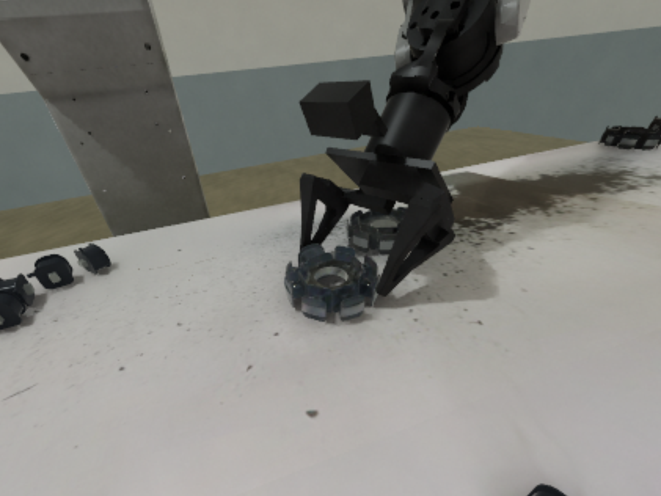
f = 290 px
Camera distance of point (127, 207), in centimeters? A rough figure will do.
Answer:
51 cm
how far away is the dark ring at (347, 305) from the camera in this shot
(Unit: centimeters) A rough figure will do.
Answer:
23 cm
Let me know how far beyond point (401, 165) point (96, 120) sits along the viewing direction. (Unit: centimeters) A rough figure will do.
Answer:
21 cm
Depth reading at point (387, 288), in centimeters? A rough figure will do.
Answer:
25 cm
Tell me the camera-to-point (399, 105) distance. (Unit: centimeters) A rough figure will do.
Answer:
26 cm
